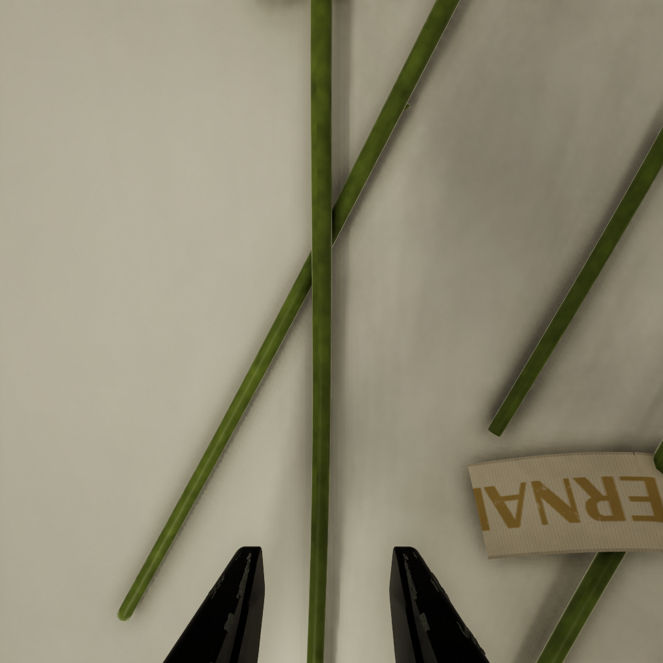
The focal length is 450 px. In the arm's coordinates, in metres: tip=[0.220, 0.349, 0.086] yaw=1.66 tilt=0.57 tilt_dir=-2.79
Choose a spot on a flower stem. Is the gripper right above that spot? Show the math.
Flower stem: at (324, 384)
Where the gripper would land: (352, 506)
Gap right in the picture ~ -0.006 m
Gap up in the picture ~ 0.038 m
Picture right, in the arm's axes = (cos(yaw), sin(yaw)) = (cos(1.66), sin(1.66)) = (-0.089, 0.996)
Picture up, in the arm's axes = (-sin(yaw), cos(yaw)) = (-0.996, -0.089)
Move = gap right * picture right + gap up * picture up = -0.006 * (-0.089, 0.996) + 0.038 * (-0.996, -0.089) = (-0.037, -0.009) m
Target = tip + move = (0.220, 0.349) + (-0.037, -0.009) = (0.183, 0.340) m
Length of the move = sqrt((-0.037)**2 + (-0.009)**2) = 0.038 m
Lined up (within 0.02 m)? 0.038 >= 0.02, so no
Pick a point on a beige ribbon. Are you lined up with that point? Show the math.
Beige ribbon: at (553, 508)
Where the gripper would land: (352, 506)
Gap right in the picture ~ 0.053 m
Gap up in the picture ~ 0.007 m
Picture right, in the arm's axes = (cos(yaw), sin(yaw)) = (cos(1.66), sin(1.66)) = (-0.089, 0.996)
Picture up, in the arm's axes = (-sin(yaw), cos(yaw)) = (-0.996, -0.089)
Move = gap right * picture right + gap up * picture up = 0.053 * (-0.089, 0.996) + 0.007 * (-0.996, -0.089) = (-0.012, 0.052) m
Target = tip + move = (0.220, 0.349) + (-0.012, 0.052) = (0.208, 0.401) m
Length of the move = sqrt((-0.012)**2 + 0.052**2) = 0.053 m
Lined up (within 0.02 m)? 0.053 >= 0.02, so no
